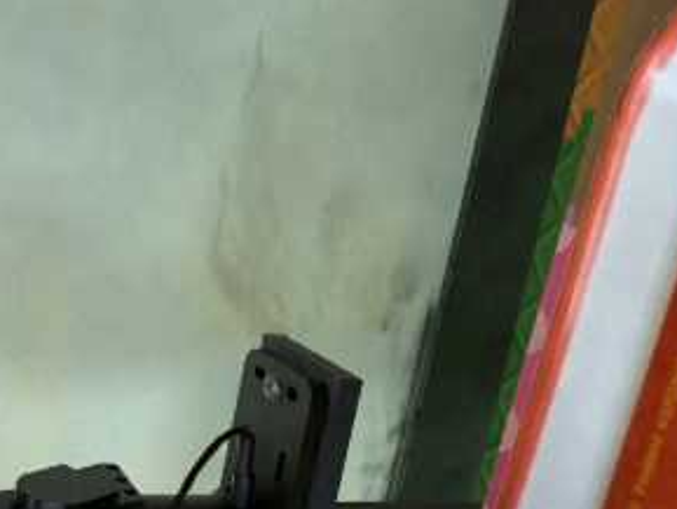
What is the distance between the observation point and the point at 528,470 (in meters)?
0.366

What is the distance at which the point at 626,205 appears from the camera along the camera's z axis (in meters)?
0.351

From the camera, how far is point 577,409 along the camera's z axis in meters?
0.362

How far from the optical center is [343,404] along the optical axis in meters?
0.505

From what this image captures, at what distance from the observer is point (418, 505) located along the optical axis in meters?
0.610

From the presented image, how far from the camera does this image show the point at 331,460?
1.666 feet

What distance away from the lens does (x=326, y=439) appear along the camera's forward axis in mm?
505

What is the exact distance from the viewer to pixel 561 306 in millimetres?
362

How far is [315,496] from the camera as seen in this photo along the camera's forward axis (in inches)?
20.00
